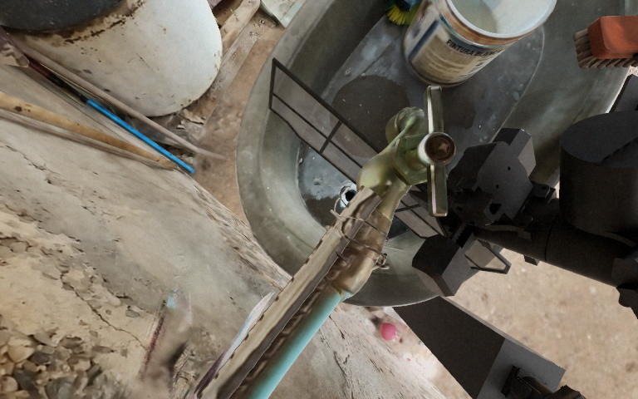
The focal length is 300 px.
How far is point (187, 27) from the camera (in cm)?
99.0
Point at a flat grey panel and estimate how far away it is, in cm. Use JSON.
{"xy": [311, 115], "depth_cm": 39.6}
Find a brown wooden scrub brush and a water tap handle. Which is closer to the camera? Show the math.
Brown wooden scrub brush: at (618, 33), depth ≈ 41.8 cm
Water tap handle: at (432, 159), depth ≈ 11.4 cm
Depths: 11.4 < 41.8
Closer to the camera: water tap handle
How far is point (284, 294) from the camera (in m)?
0.128
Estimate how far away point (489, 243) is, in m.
0.301
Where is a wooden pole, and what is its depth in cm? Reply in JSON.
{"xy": [17, 108], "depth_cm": 46.3}
